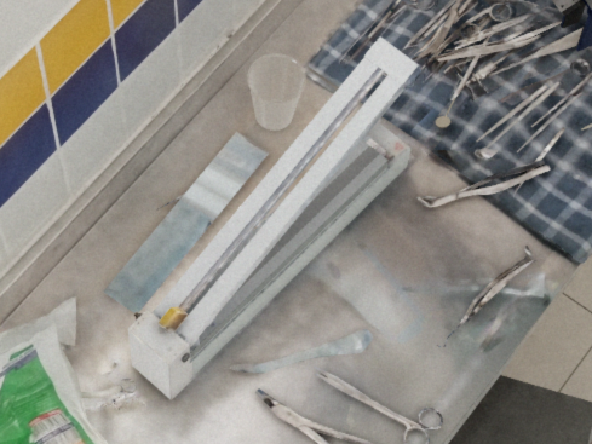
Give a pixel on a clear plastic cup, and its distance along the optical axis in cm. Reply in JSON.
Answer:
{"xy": [275, 101], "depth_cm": 203.8}

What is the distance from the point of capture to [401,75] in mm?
1780

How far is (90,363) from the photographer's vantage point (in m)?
1.867

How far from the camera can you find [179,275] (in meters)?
1.924

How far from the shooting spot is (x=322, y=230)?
1.900 meters

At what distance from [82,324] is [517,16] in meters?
0.696

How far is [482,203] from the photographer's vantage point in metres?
1.987

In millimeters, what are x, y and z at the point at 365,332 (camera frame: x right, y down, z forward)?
(80, 128, 1897)

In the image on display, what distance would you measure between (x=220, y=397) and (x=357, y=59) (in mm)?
487

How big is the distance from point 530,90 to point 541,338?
2.998ft

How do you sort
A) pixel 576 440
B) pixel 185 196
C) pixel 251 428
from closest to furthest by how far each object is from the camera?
pixel 251 428, pixel 185 196, pixel 576 440

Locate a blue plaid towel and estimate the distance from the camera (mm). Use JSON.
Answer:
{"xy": [565, 195], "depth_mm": 1994}

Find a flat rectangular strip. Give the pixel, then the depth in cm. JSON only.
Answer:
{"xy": [130, 288], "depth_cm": 190.9}

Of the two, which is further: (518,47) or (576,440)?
(576,440)

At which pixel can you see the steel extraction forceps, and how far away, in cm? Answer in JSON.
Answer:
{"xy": [530, 173], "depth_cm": 199.5}

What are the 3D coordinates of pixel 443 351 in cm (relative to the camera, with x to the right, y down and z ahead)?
(17.2, 15.1, 189.5)

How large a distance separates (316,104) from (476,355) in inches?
15.09

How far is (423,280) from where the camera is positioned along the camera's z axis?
1.936 m

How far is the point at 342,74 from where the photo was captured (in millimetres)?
2058

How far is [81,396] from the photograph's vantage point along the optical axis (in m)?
1.789

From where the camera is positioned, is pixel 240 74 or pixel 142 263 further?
pixel 240 74
